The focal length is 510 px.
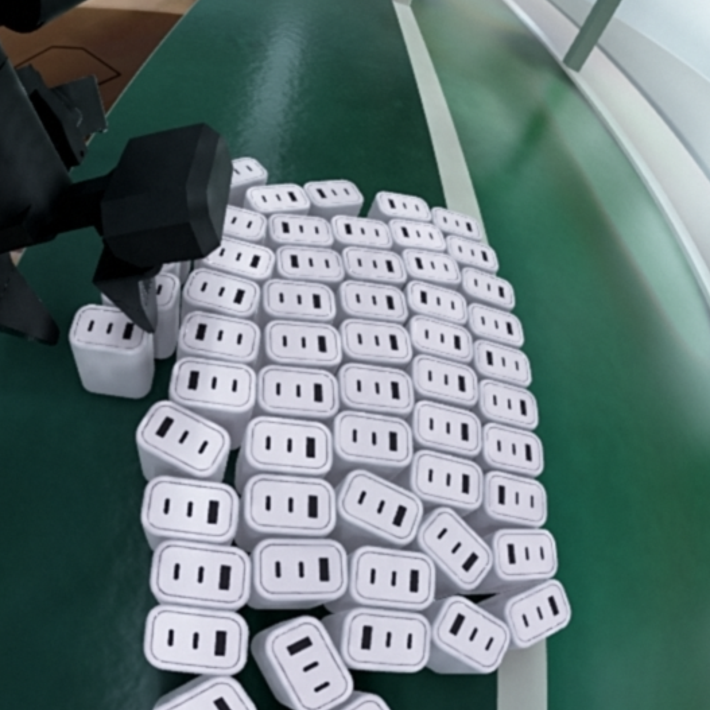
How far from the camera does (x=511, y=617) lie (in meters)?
0.229

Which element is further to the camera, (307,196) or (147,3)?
(147,3)

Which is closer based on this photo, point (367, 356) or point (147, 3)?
point (367, 356)

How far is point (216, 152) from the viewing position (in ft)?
0.585

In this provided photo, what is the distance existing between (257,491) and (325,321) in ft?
0.365

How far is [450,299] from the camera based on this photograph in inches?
13.30

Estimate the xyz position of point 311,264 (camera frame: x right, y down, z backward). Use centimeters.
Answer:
(-2.7, -5.7, -31.7)

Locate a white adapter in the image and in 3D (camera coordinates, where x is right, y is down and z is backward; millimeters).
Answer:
(233, 303), at (-69, -30, -281)

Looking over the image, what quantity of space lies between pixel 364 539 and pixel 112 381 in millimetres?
166

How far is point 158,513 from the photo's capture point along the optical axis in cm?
20.6

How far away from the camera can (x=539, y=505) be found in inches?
10.66

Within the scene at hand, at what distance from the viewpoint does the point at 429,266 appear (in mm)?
350

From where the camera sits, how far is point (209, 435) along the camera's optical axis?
234 millimetres

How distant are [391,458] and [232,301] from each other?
125mm

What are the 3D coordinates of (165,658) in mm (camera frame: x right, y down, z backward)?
(-77, 125, -173)

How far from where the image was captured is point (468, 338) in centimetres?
32.4

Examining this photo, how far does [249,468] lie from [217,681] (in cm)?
10.2

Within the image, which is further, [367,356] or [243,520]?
[367,356]
